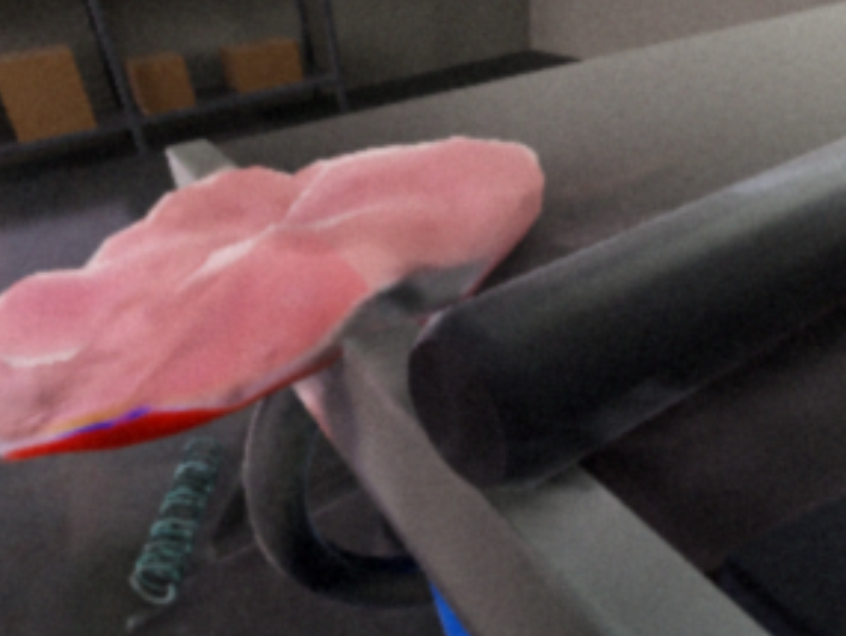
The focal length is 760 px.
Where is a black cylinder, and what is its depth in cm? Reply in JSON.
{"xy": [530, 341], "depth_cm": 12.7}
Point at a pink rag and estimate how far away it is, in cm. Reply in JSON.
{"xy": [113, 374], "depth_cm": 18.4}
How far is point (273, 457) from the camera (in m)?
0.881
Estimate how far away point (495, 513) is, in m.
0.139
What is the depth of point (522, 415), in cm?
12.5
